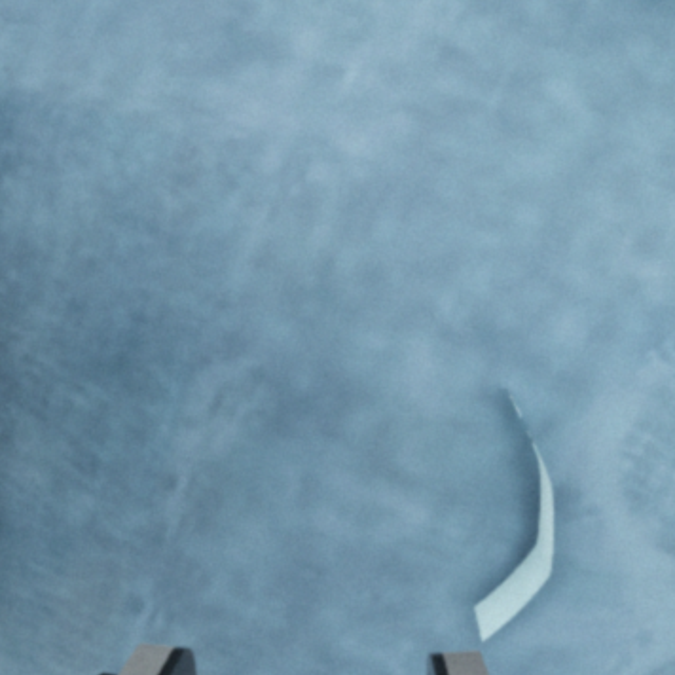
Comparing the surface at (143, 666) and the paper strip seen at (512, 596), the smaller distance from the camera belongs to the surface at (143, 666).
Relative to the camera, the surface at (473, 655) sits at a depth of 0.080 metres.
The z-distance from the camera to the surface at (160, 655) is 0.080 metres.
The distance from the camera to the surface at (165, 664) is 0.078 metres.
